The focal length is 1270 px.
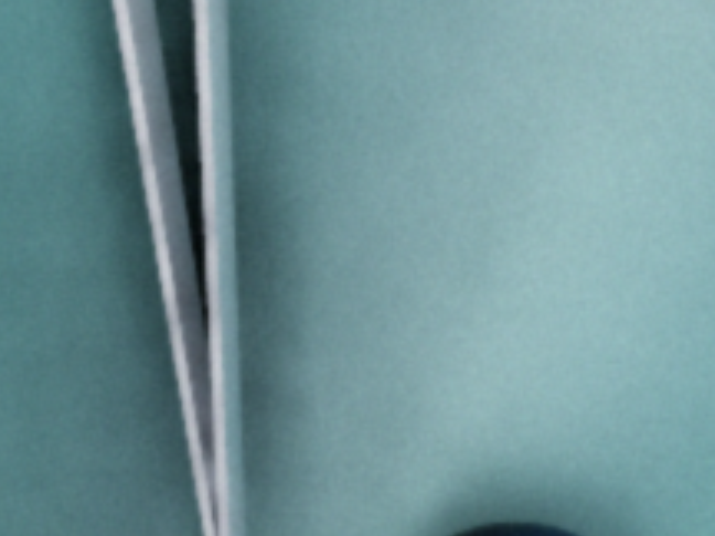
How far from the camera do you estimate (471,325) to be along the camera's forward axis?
11.3cm

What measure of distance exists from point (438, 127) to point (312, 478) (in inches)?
1.41

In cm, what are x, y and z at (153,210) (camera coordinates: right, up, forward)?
(-1.6, 0.5, 10.3)

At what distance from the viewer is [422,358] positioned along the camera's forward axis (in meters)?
0.115

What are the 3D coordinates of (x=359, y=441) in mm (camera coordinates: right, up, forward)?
(0, -16, 119)

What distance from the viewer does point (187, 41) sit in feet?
0.348

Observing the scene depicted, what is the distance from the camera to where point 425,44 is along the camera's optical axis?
10.4 cm

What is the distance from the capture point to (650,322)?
112mm

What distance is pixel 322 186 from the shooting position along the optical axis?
0.360 ft

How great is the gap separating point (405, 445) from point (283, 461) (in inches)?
0.45

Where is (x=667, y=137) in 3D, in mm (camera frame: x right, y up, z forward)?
(26, 11, 105)

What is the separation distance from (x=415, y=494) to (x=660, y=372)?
2.6 centimetres

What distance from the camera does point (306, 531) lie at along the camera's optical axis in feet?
0.403

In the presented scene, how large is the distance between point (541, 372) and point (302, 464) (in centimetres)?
2.4

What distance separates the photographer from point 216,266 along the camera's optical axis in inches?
4.12

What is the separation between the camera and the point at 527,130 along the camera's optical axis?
0.349 ft
